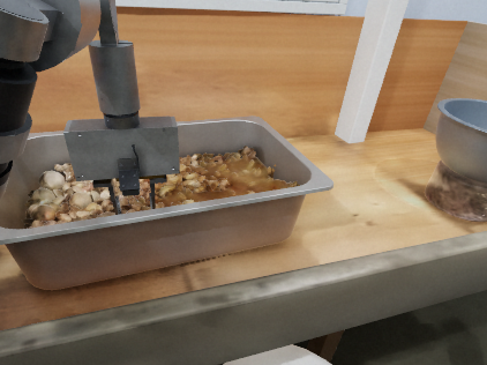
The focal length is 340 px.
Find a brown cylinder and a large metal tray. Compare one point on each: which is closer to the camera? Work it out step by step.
Brown cylinder: pixel (486, 206), depth ≈ 71.5 cm
Large metal tray: pixel (65, 263), depth ≈ 48.6 cm
Depths: 48.6 < 71.5
Closer: large metal tray
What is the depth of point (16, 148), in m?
0.195
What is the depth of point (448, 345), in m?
1.450
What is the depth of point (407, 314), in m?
1.571
